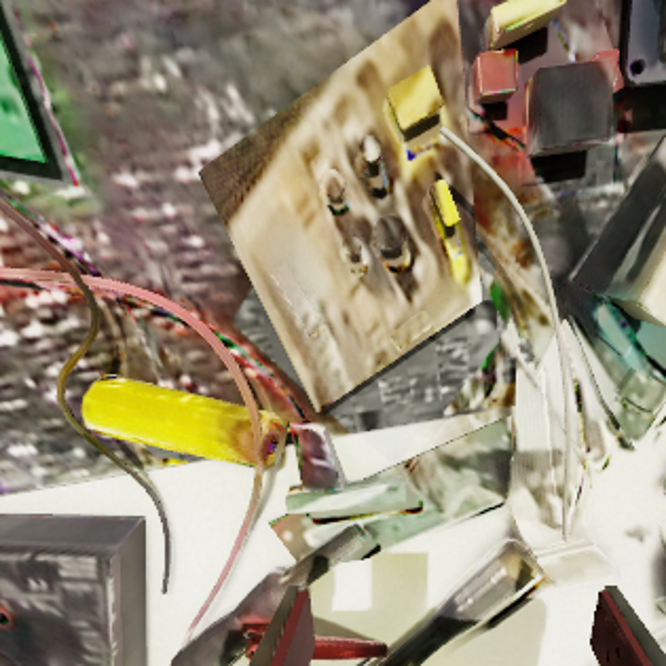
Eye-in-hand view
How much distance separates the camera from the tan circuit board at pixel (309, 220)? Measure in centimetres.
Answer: 15.5 centimetres or so.
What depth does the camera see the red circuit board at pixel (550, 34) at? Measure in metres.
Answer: I'd say 0.142 metres.
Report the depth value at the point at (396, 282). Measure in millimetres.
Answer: 154 millimetres, roughly.
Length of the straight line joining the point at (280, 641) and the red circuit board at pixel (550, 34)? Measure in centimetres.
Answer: Somewhere around 19.2 centimetres.
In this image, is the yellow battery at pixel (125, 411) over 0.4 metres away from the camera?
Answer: No.
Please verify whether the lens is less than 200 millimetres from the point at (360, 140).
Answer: Yes.
